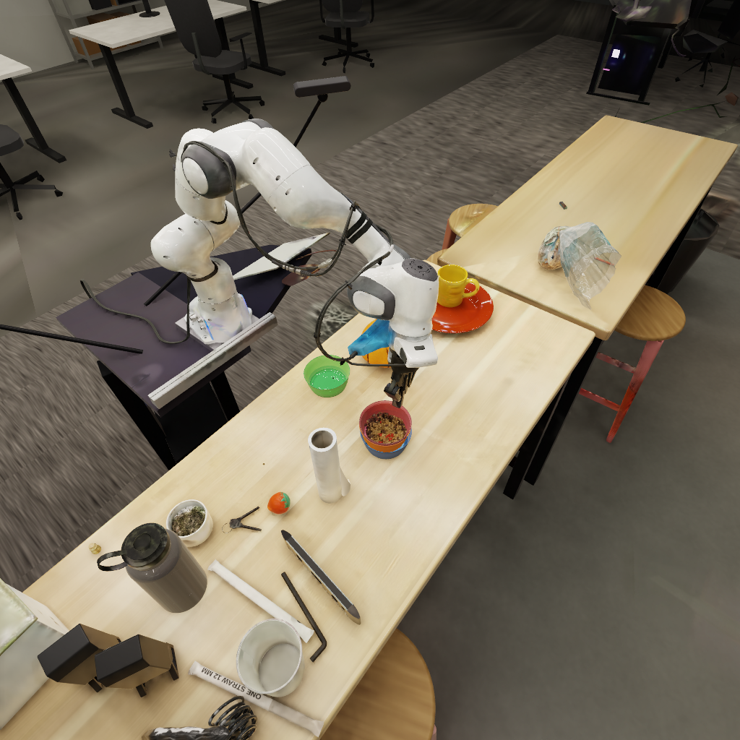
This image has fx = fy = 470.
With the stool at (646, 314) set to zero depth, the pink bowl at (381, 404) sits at -29.7 in.
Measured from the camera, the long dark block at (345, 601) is 33.2 in away.
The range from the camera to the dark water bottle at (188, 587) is 32.8 in.
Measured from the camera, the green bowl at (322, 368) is 49.8 in away.
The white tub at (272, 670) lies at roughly 31.9 in from the camera.
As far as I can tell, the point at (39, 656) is 27.0 in from the camera.
